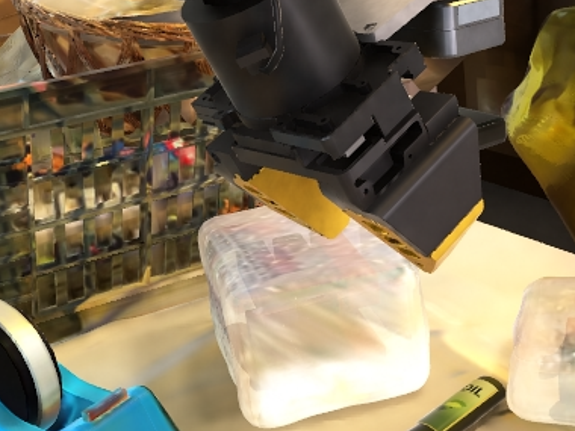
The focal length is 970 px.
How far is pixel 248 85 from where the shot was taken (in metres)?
0.369

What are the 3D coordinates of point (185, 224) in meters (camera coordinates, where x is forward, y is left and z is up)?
(0.811, 0.085, -0.007)

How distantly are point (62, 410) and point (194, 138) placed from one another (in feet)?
0.920

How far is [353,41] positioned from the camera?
0.380 m

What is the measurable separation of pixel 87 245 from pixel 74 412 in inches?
8.62

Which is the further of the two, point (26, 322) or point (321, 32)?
point (26, 322)

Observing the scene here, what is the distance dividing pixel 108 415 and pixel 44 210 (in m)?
0.278

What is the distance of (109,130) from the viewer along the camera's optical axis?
83.7 cm

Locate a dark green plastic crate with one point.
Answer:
(0,158)

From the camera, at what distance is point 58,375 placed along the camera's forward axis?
1.839ft

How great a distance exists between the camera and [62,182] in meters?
0.755

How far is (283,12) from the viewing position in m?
0.351

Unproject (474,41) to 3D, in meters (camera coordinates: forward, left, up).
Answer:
(0.412, -0.081, 0.075)

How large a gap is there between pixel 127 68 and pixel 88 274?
167 millimetres

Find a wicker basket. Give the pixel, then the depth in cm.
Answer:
[127, 47], 77.0 cm

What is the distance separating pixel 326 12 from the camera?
1.191 ft

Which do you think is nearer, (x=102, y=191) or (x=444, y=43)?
(x=444, y=43)

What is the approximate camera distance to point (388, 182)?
0.367 meters

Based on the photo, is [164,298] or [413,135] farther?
[164,298]
